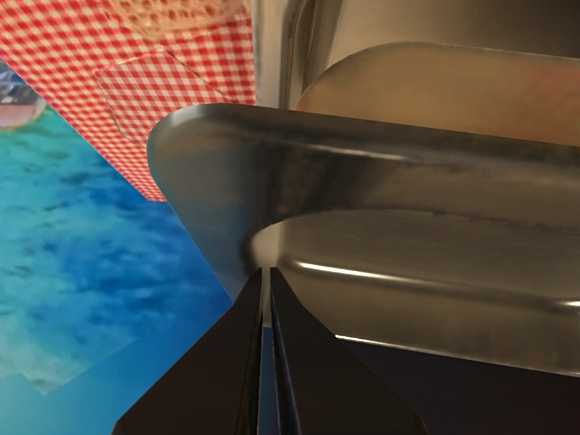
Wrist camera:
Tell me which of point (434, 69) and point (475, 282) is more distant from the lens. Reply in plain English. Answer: Point (475, 282) is further.
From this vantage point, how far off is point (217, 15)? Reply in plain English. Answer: 20.8 centimeters, roughly.
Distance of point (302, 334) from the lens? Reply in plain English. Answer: Maybe 6.5 centimeters.
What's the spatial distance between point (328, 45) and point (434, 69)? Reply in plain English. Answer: Around 13.2 centimeters, point to point.
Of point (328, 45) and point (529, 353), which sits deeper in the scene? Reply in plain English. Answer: I think point (529, 353).
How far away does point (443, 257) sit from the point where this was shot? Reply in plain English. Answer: It's 22.0 centimeters away.
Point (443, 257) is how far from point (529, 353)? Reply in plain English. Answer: Somewhere around 14.2 centimeters.
